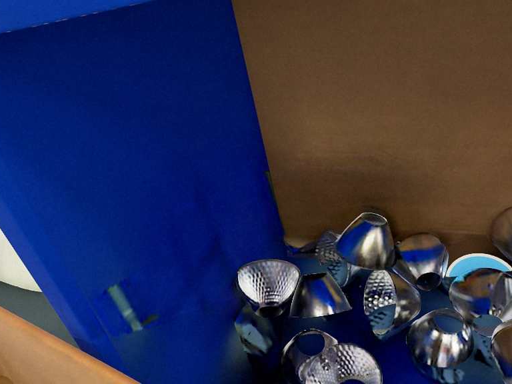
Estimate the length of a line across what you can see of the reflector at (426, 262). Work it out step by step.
True size ≈ 6.7 cm
Endpoints: (395, 243), (444, 274)
Size in the image = √((444 − 395)² + (274 − 243)²) = 58 px
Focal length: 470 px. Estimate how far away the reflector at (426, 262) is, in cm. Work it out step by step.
Distance from the camera = focal length × true size / size in the image = 470 × 6.7 / 58 = 54.3 cm
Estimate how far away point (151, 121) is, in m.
0.383
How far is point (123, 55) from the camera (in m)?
0.349
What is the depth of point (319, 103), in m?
0.503
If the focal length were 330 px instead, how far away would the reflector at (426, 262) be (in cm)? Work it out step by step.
Distance from the camera = focal length × true size / size in the image = 330 × 6.7 / 58 = 38.1 cm
